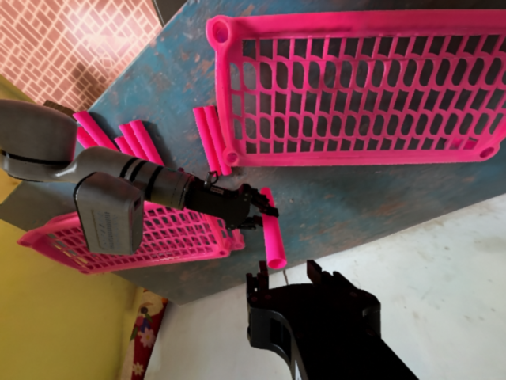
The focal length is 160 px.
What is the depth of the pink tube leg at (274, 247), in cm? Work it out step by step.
Physical span ≈ 7.9 cm
Edge pixels: (271, 216), (277, 269)
Apparent span = √((277 - 271)² + (269 - 216)²) = 53 px
Depth = focal length × physical span / apparent span = 160 × 7.9 / 53 = 23.8 cm
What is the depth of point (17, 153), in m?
0.182
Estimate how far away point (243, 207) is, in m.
0.256
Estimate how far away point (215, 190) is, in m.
0.249
